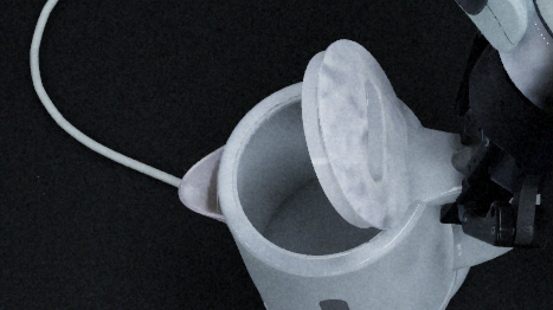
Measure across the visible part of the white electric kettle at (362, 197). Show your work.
Physical size ≈ 14.7 cm
Edge pixels: (260, 296), (433, 129)
Size in the image = √((433 - 260)² + (296 - 129)²) = 240 px
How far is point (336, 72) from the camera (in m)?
0.729
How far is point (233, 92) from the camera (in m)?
1.061
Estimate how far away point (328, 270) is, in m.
0.776
